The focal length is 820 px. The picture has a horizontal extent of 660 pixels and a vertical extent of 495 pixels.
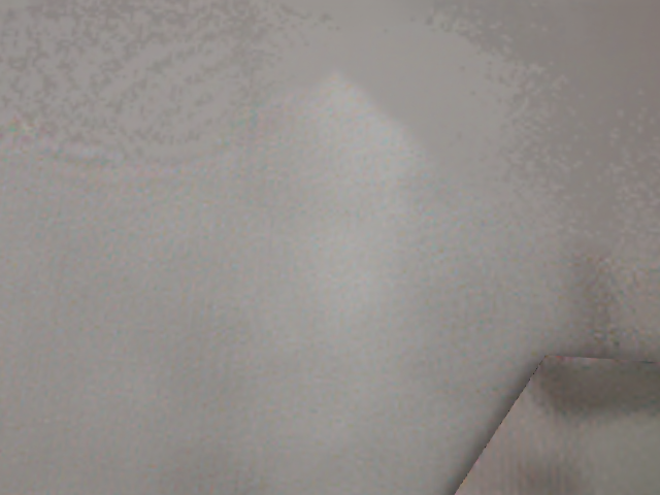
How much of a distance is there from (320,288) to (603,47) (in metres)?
0.098

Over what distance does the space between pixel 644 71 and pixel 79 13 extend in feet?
0.501

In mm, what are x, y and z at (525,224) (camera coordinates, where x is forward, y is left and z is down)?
(209, -50, -6)

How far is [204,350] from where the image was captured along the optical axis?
0.685 ft

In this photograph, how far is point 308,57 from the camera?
0.221 meters

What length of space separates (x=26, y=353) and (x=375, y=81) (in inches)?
4.54

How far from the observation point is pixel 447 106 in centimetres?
21.6

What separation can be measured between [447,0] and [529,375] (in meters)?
0.101

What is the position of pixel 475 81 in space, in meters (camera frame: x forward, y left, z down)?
(0.217, -0.038, -0.044)

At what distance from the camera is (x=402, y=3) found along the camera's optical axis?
222 millimetres

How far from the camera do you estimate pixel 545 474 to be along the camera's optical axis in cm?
19.4

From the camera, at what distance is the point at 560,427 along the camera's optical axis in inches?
7.69

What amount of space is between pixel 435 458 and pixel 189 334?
69mm

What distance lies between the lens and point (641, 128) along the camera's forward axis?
0.695 feet

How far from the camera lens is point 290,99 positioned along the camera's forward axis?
0.719ft

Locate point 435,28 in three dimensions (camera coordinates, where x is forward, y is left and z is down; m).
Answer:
(0.220, -0.028, -0.059)

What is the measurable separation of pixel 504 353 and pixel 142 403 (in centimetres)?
9.2

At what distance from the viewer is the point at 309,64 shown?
0.723 ft
